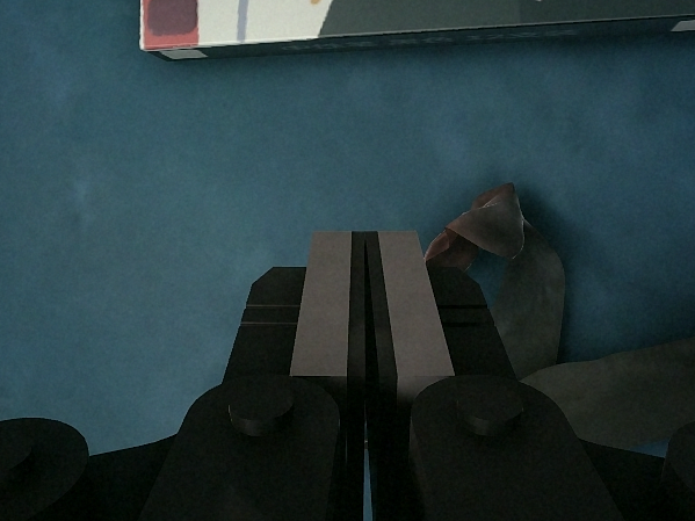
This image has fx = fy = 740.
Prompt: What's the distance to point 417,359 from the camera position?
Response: 67 millimetres.

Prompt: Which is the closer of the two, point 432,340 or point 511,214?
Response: Point 432,340.

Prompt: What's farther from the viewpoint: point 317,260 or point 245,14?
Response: Point 245,14.

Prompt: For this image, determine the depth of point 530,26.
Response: 173 millimetres.

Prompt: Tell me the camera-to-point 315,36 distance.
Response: 183 millimetres.

